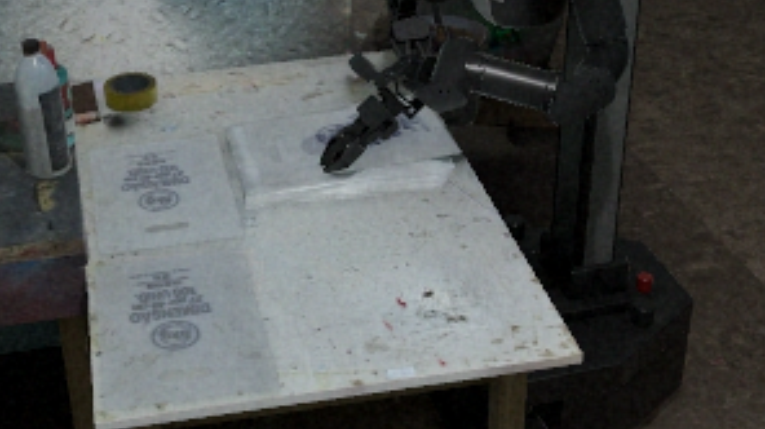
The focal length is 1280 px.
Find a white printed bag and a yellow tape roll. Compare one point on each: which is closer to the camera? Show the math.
White printed bag: pixel (311, 140), depth ≈ 265.8 cm
Yellow tape roll: pixel (135, 83), depth ≈ 295.4 cm
Compare the depths: 265.8 < 295.4
Closer to the camera: white printed bag
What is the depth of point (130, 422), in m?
1.987
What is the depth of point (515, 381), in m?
2.170
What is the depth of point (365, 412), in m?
3.092
